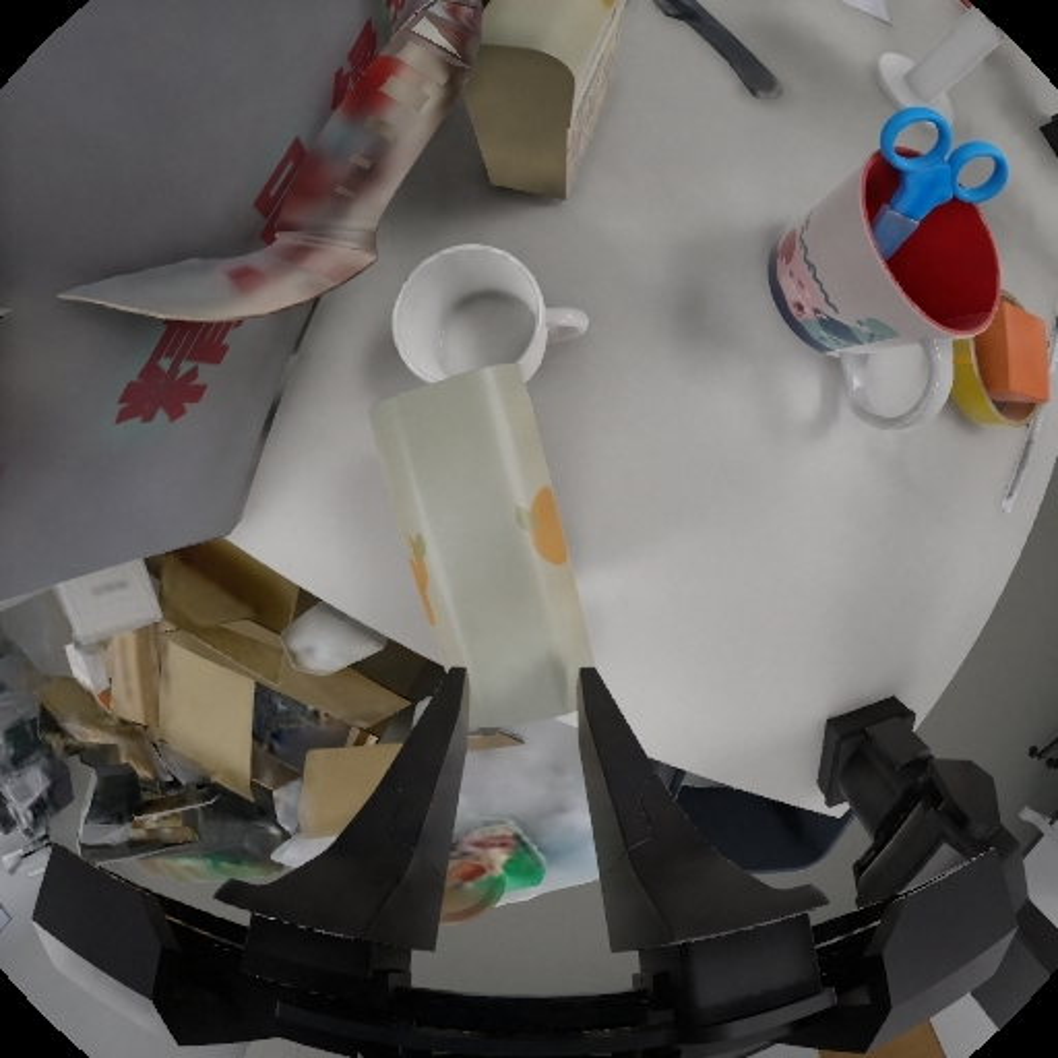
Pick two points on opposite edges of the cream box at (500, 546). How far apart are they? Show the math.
True size ≈ 4.5 cm
Edge pixels: (411, 569), (563, 531)
Size in pixels = √((563 - 411)² + (569 - 531)²) = 157 px
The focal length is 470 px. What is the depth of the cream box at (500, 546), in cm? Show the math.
Depth = focal length · true size / size in pixels = 470 · 4.5 / 157 = 13.5 cm
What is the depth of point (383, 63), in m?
0.081
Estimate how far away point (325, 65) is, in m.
0.072
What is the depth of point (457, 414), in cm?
11.8
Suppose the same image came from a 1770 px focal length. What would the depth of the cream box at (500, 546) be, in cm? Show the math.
Depth = focal length · true size / size in pixels = 1770 · 4.5 / 157 = 50.7 cm
